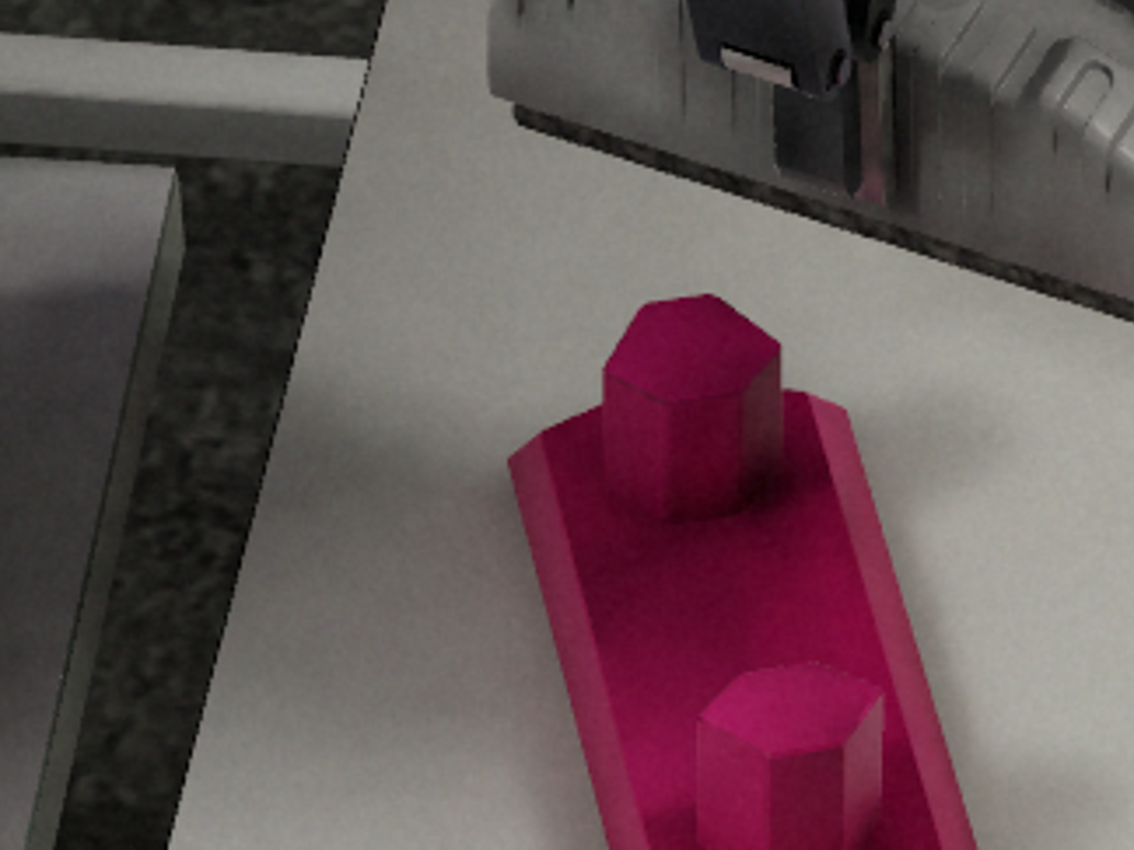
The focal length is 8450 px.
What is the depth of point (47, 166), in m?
1.652
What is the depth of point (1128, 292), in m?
1.522
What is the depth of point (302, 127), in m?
2.441
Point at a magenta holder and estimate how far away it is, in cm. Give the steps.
Position in the image: (698, 662)
Opposite edges: (557, 644), (888, 554)
Apparent span = sqrt((888 - 557)^2 + (644 - 554)^2) = 343 px
Actual span ≈ 6.5 cm
Depth = focal length * actual span / apparent span = 8450 * 6.5 / 343 = 160.1 cm
